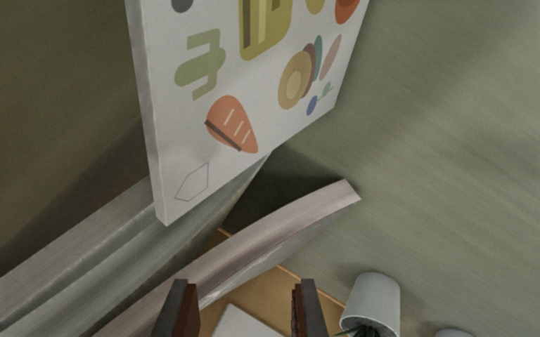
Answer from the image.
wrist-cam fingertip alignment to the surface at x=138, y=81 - left 3.7 centimeters, up 7.0 centimeters
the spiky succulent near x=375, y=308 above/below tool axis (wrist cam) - down 17.9 centimeters
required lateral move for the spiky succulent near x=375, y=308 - right
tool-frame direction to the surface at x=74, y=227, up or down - down
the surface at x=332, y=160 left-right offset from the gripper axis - right 6.1 centimeters
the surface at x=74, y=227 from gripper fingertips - 12.9 centimeters
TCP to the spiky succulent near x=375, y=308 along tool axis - 16.9 centimeters
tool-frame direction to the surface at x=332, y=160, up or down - down
